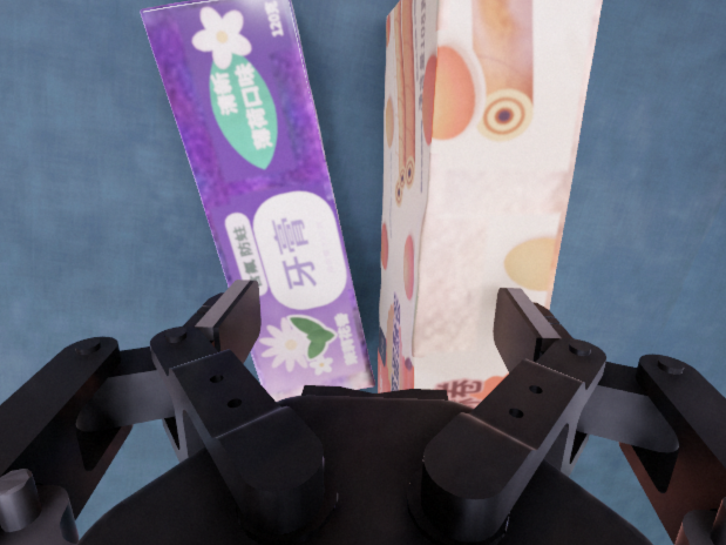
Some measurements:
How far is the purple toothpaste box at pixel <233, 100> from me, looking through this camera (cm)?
16.3
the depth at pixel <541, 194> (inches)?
5.5
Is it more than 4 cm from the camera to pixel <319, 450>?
Yes
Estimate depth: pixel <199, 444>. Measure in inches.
3.5
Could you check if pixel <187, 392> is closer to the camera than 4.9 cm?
No
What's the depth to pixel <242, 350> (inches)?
5.3
